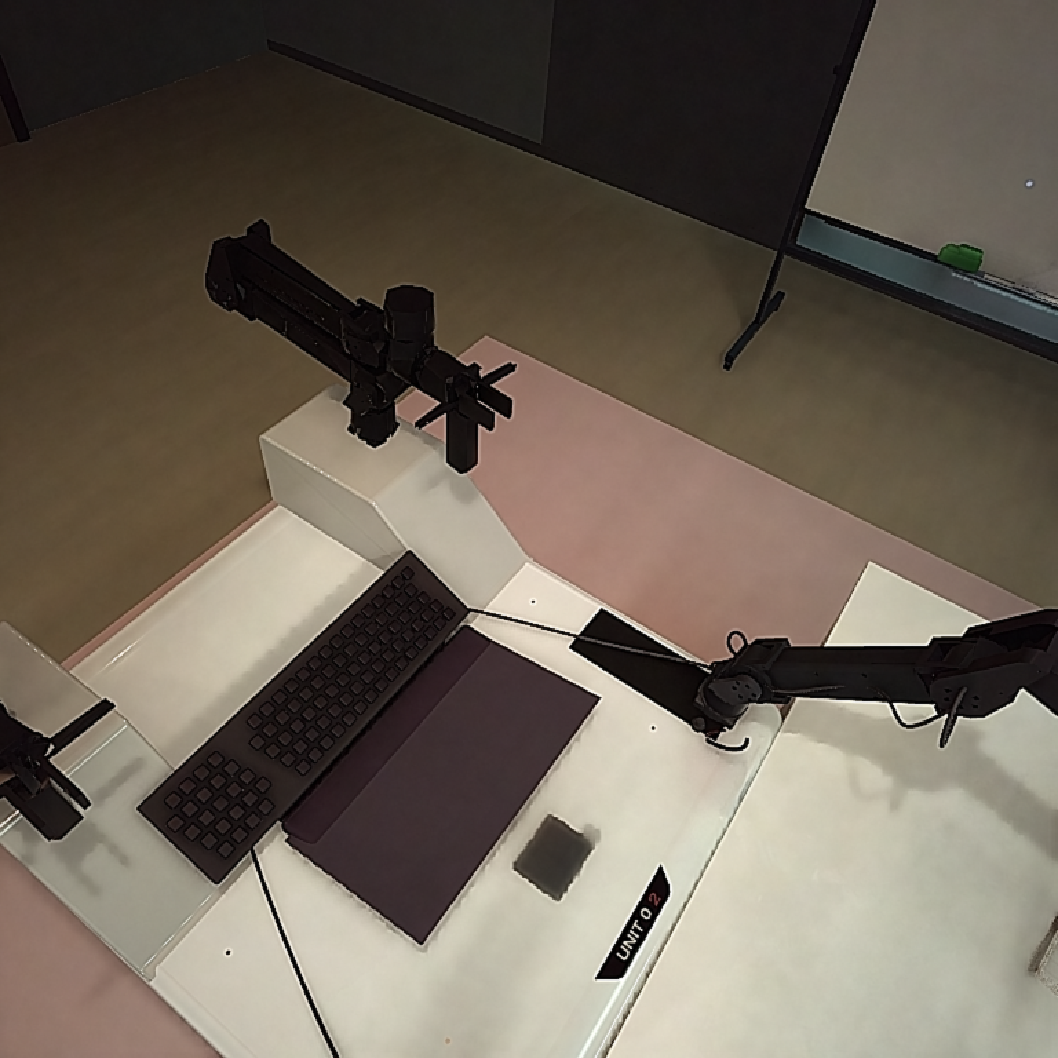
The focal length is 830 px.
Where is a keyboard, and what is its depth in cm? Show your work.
Location: (387, 631)
Edge pixels: (176, 846), (444, 584)
Apparent size = sqrt((444 - 176)^2 + (846 - 584)^2) = 375 px
Physical size: about 43.5 cm
Depth = focal length * physical size / apparent size = 830 * 43.5 / 375 = 96.3 cm
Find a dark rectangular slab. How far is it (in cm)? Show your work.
Location: (489, 751)
Edge pixels: (347, 889), (518, 654)
Apparent size = sqrt((518 - 347)^2 + (889 - 654)^2) = 291 px
Physical size: about 35.1 cm
Depth = focal length * physical size / apparent size = 830 * 35.1 / 291 = 100.1 cm
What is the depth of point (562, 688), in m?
1.066
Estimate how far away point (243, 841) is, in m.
0.893
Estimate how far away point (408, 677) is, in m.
1.047
